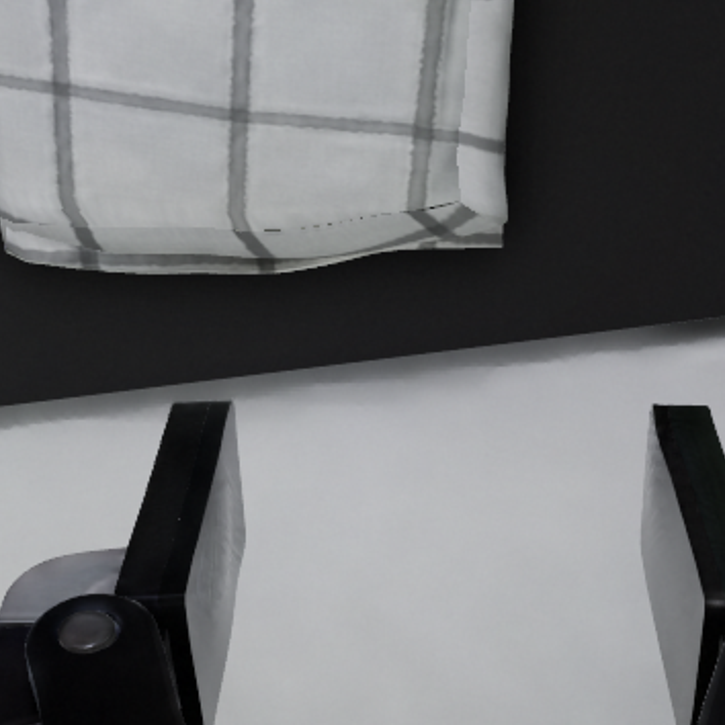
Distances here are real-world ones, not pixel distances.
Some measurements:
- Euclidean pixel (715, 168)–pixel (254, 117): 98 mm.
- distance camera to pixel (721, 594): 149 mm.
- depth of pixel (11, 271): 351 mm.
- pixel (254, 117) camera distance: 307 mm.
- direct distance pixel (721, 594)–pixel (289, 105): 180 mm.
